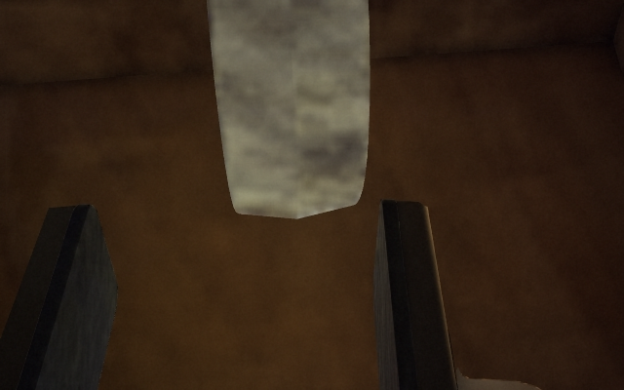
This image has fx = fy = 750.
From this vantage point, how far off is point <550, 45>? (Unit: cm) 21.3 cm
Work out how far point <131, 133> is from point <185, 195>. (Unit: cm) 2.9 cm
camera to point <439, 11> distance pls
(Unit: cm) 20.4 cm
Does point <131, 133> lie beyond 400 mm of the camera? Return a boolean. False
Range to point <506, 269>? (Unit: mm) 174 mm
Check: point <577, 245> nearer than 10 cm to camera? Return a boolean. False
